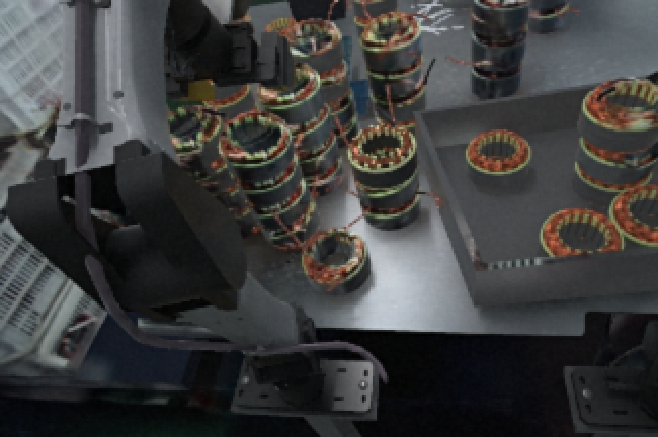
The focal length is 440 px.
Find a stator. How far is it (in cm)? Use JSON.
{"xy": [320, 55], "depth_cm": 79.4}
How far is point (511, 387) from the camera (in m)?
1.270
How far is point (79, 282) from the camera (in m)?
0.279
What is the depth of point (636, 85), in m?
0.642
